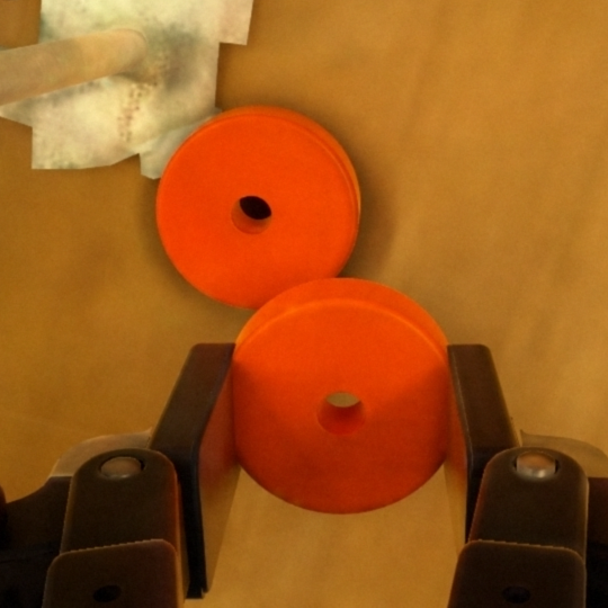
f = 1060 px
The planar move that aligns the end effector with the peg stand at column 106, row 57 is 2 inches to the left and 2 inches up.
